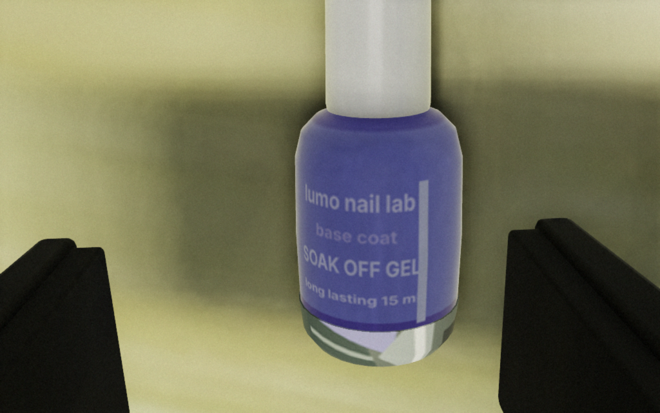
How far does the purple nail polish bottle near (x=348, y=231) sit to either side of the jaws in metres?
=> About 0.006 metres to the right, I think.
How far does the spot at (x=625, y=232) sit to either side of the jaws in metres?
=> About 0.059 metres to the right, I think.
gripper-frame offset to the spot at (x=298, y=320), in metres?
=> Move the gripper 0.003 metres to the left, 0.033 metres down and 0.061 metres forward.
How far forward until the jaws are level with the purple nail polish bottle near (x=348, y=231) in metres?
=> About 0.029 metres.
